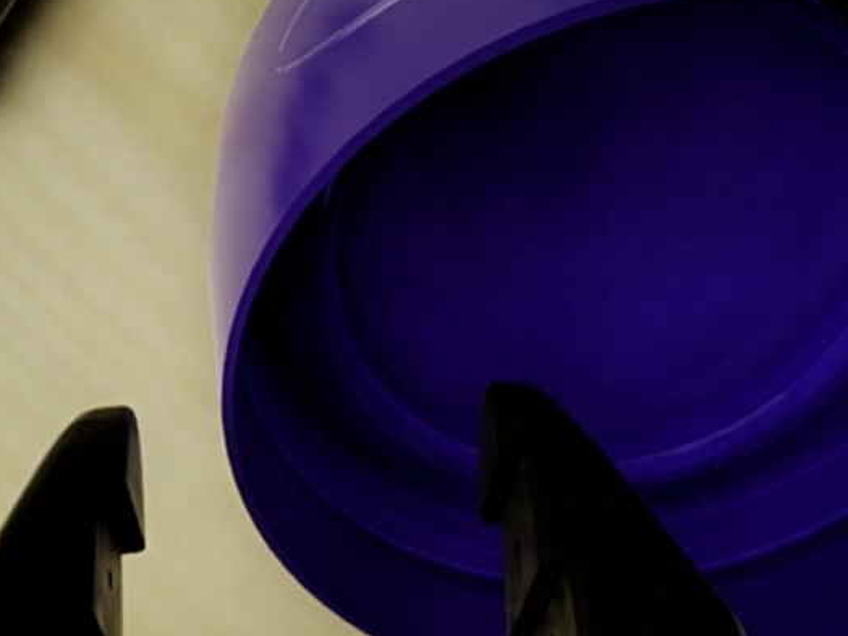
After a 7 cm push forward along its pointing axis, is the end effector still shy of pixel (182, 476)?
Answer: No
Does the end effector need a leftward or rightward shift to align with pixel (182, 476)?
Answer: The answer is left.
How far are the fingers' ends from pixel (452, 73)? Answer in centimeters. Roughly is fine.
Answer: About 3 cm.
